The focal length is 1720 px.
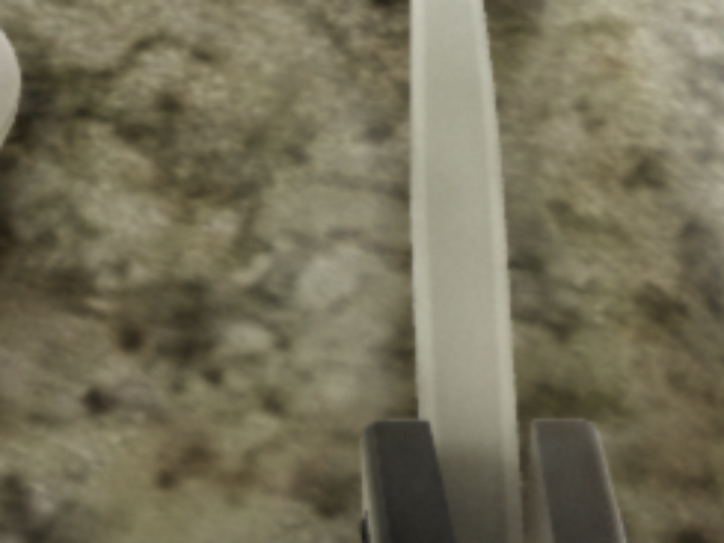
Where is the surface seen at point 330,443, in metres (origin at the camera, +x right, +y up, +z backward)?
(-0.004, -0.021, -0.206)

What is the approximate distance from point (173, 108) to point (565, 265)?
0.198 ft

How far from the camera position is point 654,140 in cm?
24.4

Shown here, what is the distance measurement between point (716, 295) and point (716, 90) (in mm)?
40

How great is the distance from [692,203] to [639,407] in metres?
0.037

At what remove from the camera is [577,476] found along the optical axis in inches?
6.13

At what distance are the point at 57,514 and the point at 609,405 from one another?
0.223 feet

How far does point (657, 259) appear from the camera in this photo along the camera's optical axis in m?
0.228

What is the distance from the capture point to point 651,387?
21.4 cm

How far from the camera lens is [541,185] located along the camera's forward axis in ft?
0.776

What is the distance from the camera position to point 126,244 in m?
0.225

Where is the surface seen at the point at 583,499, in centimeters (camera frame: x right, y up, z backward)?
(1.9, -2.0, -15.0)

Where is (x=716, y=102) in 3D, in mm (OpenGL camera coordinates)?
(52, 25, -250)

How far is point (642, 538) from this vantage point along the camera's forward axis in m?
0.199

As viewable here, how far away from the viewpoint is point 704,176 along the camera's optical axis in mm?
239

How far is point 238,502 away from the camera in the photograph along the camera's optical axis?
0.200 meters
